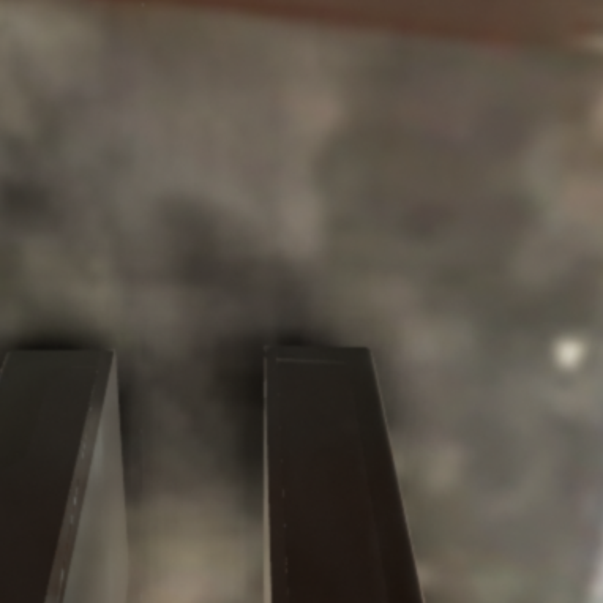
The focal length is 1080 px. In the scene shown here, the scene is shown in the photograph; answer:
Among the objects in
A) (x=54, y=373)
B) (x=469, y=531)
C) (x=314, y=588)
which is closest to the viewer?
(x=314, y=588)

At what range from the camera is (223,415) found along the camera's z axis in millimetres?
88

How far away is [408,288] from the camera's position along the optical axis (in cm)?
8.4

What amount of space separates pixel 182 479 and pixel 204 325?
0.015 meters

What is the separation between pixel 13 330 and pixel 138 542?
0.075 ft

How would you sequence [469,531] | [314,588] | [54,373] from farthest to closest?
1. [469,531]
2. [54,373]
3. [314,588]

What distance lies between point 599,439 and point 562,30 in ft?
0.116

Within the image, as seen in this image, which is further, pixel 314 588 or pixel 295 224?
pixel 295 224

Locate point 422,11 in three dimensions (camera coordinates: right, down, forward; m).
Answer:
(0.008, -0.019, 0.073)

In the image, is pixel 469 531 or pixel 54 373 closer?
pixel 54 373

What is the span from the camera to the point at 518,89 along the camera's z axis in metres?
0.077

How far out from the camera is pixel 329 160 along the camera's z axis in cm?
7.9

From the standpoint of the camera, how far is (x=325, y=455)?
6.7 centimetres

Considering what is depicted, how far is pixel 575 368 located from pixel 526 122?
2.2 cm

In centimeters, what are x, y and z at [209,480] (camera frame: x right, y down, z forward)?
(-0.8, 1.5, 9.1)

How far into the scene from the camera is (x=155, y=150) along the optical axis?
7.7cm

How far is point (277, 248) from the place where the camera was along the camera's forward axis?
0.268ft

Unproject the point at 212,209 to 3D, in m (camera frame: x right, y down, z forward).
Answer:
(-0.007, -0.007, 0.079)

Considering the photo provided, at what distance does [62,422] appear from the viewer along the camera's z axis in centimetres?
7.0

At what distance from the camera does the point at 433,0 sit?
0.073 metres

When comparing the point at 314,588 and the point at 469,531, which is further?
the point at 469,531
